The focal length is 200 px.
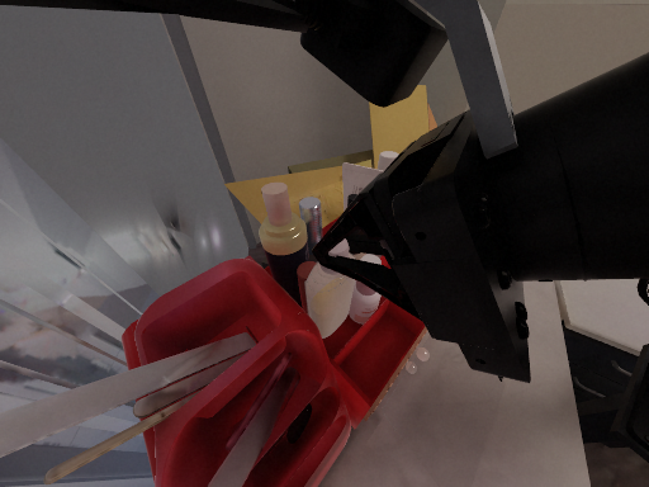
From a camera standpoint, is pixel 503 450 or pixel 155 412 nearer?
pixel 155 412

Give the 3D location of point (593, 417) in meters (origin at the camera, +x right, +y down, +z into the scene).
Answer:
(0.492, 0.318, 0.372)

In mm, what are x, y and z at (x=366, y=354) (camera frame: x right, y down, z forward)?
(51, 133, 245)

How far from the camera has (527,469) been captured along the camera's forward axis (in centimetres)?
26.6

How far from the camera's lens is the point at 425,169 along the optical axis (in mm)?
77

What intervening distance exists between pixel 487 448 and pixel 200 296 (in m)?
0.42

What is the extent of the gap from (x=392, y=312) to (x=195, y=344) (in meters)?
0.23

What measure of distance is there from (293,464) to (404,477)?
6.49 inches

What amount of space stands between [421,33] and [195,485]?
267 millimetres

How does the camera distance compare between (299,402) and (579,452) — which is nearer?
(299,402)

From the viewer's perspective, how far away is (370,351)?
247 mm

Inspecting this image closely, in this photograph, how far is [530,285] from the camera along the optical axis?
47.2cm

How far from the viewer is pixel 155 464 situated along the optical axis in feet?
0.38

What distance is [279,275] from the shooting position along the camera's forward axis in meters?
0.22

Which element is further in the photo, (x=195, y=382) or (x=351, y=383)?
(x=351, y=383)

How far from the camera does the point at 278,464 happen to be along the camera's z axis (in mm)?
222

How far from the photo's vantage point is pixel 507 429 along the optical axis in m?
0.29
